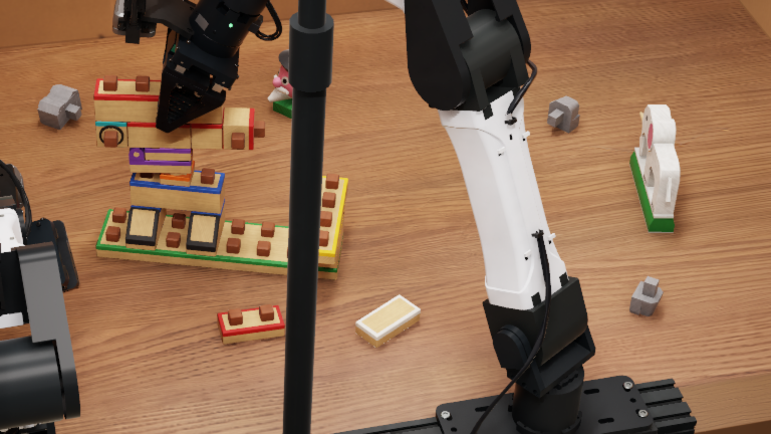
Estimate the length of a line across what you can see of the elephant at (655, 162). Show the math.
Real size ≈ 14.2 cm
Endpoints: (655, 104), (655, 232)
Size in pixels = 232 − 104 = 128 px
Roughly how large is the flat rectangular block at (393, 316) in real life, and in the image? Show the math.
Real size ≈ 6.5 cm
Endpoints: (362, 337), (413, 304)
Size in pixels = √((413 − 362)² + (337 − 304)²) = 61 px
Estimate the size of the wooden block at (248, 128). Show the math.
Real size ≈ 4.4 cm
Endpoints: (222, 128), (264, 128)
Size in pixels = 264 − 222 = 42 px
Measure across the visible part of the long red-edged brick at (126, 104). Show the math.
Real size ≈ 4.3 cm
Endpoints: (126, 79), (126, 121)
Size in pixels = 121 − 79 = 42 px
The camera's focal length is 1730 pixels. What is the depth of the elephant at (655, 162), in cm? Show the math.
Distance from the camera = focal length × real size / size in pixels = 1730 × 14.2 / 128 = 191.9 cm
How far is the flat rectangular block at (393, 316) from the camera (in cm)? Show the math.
Distance from the camera = focal length × real size / size in pixels = 1730 × 6.5 / 61 = 184.3 cm
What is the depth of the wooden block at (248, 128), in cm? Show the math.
Distance from the camera = focal length × real size / size in pixels = 1730 × 4.4 / 42 = 181.2 cm
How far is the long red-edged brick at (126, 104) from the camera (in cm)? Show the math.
Distance from the camera = focal length × real size / size in pixels = 1730 × 4.3 / 42 = 177.1 cm
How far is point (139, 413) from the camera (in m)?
1.657
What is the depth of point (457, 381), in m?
1.714
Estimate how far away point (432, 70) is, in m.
1.467
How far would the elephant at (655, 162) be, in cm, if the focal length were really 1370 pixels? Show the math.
Distance from the camera = focal length × real size / size in pixels = 1370 × 14.2 / 128 = 152.0 cm
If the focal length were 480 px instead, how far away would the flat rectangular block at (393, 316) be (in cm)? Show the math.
Distance from the camera = focal length × real size / size in pixels = 480 × 6.5 / 61 = 51.1 cm
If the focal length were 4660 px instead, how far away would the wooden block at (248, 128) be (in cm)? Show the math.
Distance from the camera = focal length × real size / size in pixels = 4660 × 4.4 / 42 = 488.2 cm
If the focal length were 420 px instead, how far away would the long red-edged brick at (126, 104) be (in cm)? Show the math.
Distance from the camera = focal length × real size / size in pixels = 420 × 4.3 / 42 = 43.0 cm
